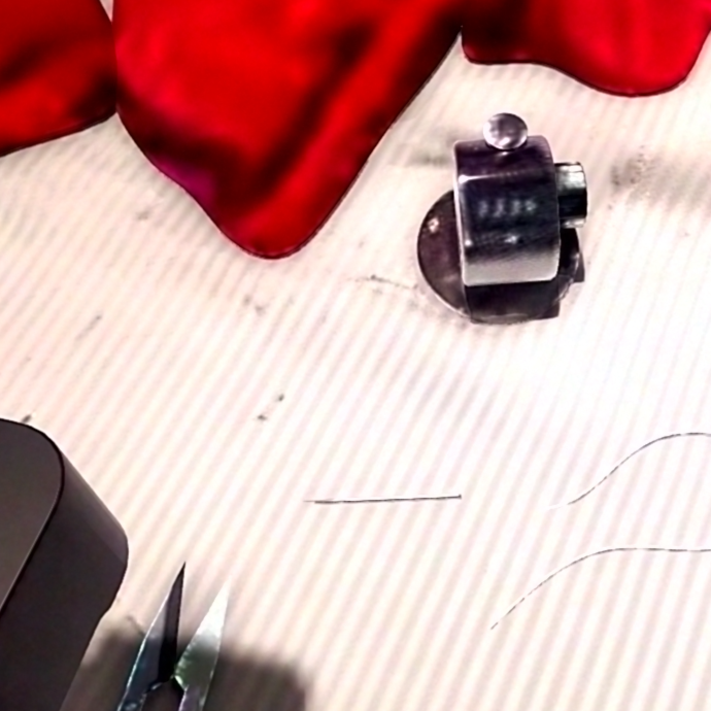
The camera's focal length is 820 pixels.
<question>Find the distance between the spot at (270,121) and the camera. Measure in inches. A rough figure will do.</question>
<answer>12</answer>
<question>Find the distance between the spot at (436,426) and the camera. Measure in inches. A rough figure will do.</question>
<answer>10</answer>
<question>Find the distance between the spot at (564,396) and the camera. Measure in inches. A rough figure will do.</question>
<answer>10</answer>
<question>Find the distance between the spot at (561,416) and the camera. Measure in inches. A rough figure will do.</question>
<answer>10</answer>
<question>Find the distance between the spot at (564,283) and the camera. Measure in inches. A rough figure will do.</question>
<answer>11</answer>
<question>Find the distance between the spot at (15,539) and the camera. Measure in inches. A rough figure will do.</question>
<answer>4</answer>
